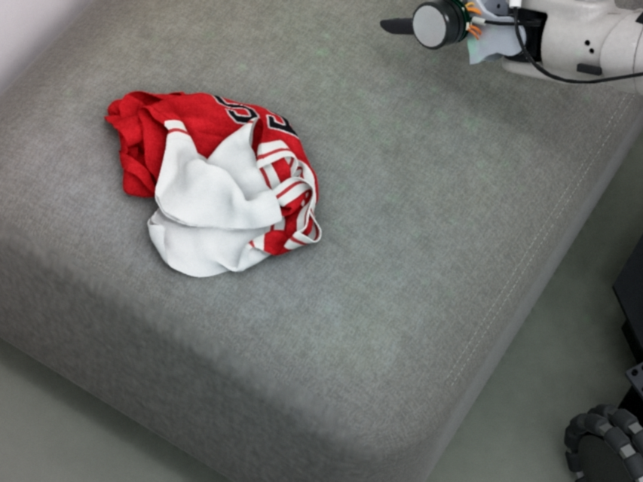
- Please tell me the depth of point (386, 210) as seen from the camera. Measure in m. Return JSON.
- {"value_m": 1.38}
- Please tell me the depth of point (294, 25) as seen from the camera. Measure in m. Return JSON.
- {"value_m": 1.49}
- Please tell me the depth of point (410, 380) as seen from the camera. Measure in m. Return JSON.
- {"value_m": 1.33}
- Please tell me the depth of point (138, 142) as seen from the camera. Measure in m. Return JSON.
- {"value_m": 1.36}
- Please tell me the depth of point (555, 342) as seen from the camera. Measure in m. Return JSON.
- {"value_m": 1.79}
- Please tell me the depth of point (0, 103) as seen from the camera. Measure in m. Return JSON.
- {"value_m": 1.47}
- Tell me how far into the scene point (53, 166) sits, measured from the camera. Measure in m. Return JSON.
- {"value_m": 1.39}
